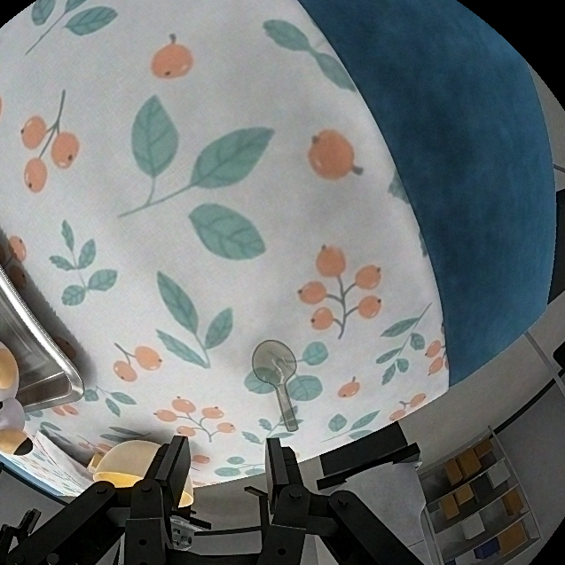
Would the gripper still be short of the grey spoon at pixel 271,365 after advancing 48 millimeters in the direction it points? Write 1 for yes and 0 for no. 1
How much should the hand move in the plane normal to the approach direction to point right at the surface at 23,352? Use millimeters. 199 millimeters to the left / 29 millimeters up.
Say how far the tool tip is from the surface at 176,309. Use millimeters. 95 millimeters.
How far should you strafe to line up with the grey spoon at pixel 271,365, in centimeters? 3.0 centimeters to the right.
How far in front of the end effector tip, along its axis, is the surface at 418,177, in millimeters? 24 millimeters.
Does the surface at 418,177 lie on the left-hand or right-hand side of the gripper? Right.
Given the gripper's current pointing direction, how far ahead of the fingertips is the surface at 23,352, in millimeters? 62 millimeters.
